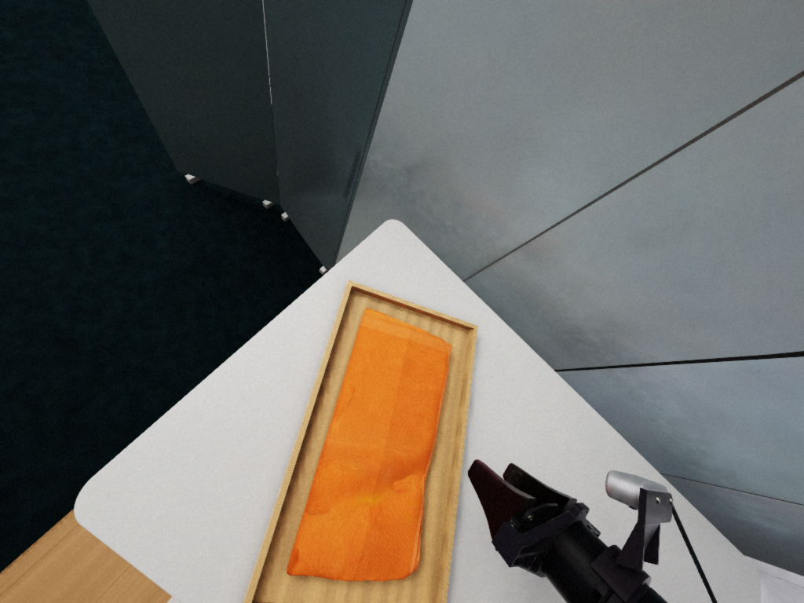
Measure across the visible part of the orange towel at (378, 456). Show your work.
True span: about 16.3 cm
Edge pixels: (325, 440), (427, 471)
Span in the image = sqrt((427 - 325)^2 + (471 - 440)^2) = 107 px
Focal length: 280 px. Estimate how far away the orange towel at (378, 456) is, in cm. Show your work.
Distance = focal length * true span / span in the image = 280 * 16.3 / 107 = 42.7 cm
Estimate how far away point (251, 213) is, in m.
1.22
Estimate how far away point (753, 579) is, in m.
0.64
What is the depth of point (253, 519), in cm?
35.2
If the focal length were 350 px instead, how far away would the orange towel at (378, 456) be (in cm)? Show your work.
Distance = focal length * true span / span in the image = 350 * 16.3 / 107 = 53.3 cm
